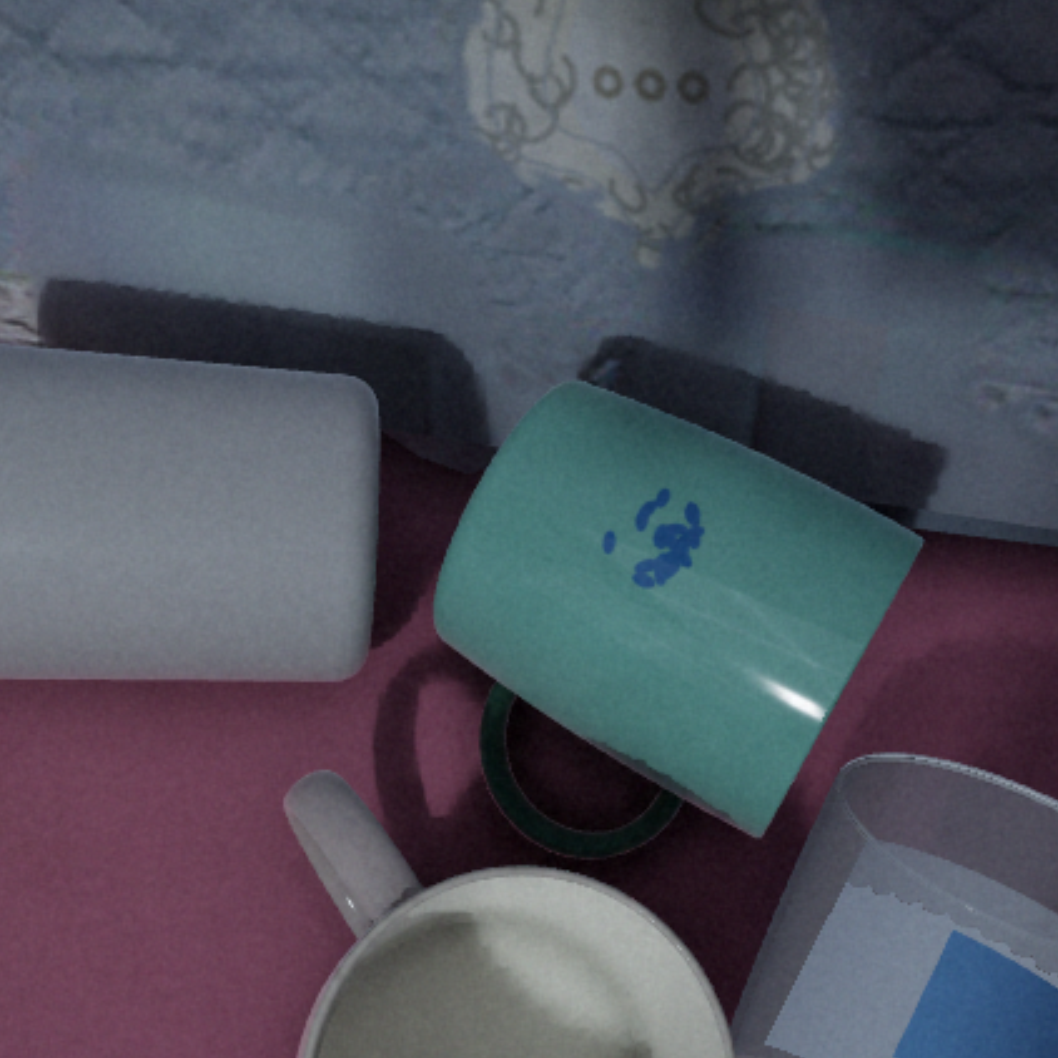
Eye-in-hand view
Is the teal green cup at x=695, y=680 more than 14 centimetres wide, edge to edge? Nope.
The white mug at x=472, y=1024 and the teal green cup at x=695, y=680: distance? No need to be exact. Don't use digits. Eleven centimetres.
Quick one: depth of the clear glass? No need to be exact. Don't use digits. Thirty-three centimetres.
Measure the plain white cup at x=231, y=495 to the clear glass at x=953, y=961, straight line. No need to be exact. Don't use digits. Eighteen centimetres.
